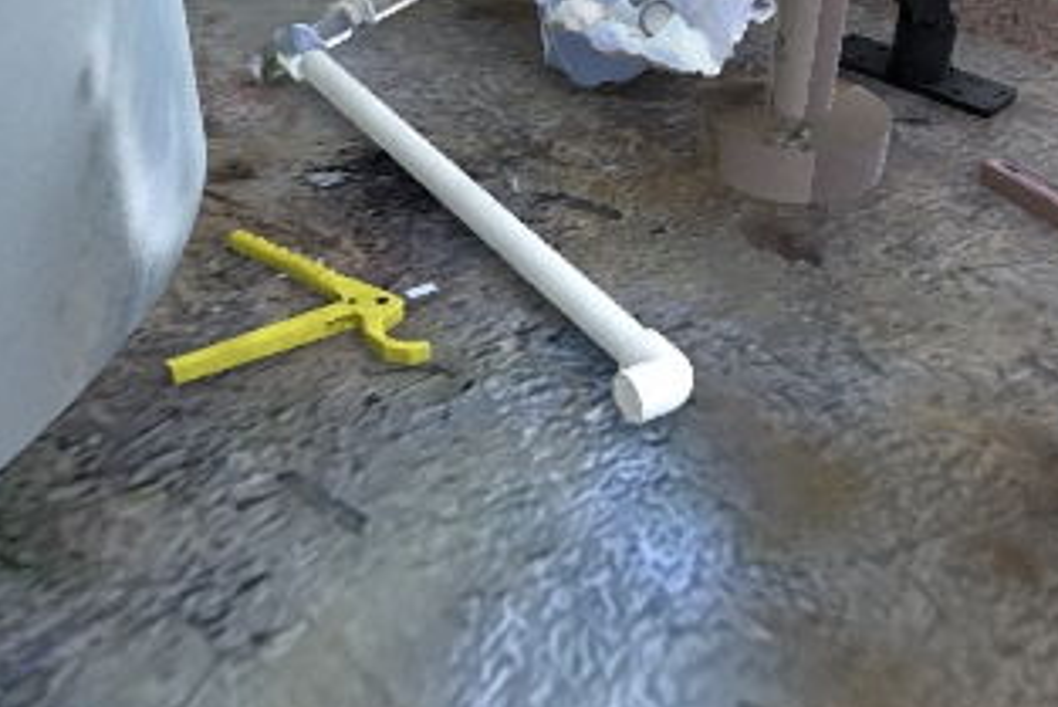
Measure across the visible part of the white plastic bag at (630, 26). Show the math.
True size ≈ 19.6 cm
Edge pixels: (537, 5), (732, 51)
Size in the image = √((732 - 537)² + (51 - 5)²) = 200 px
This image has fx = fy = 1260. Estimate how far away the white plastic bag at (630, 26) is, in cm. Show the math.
Depth = focal length · true size / size in the image = 1260 · 19.6 / 200 = 123.5 cm
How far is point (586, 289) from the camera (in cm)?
89.4
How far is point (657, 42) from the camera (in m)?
1.182
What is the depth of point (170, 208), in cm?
57.3
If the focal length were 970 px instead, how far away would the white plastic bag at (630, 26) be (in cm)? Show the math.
Depth = focal length · true size / size in the image = 970 · 19.6 / 200 = 95.1 cm
